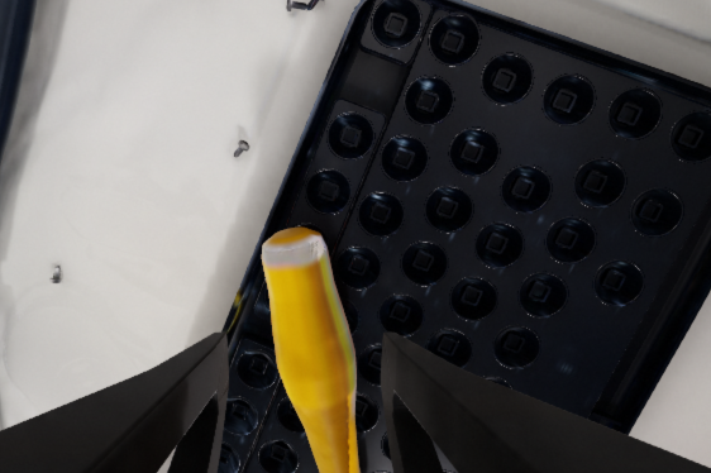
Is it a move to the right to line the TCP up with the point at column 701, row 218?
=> yes
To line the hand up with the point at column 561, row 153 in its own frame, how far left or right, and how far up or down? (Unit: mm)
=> right by 77 mm, then up by 39 mm
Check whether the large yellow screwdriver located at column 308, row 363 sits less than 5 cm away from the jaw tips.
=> yes
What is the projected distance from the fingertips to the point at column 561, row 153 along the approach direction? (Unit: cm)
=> around 4.5 cm
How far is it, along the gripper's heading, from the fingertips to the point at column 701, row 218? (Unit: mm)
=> around 42 mm
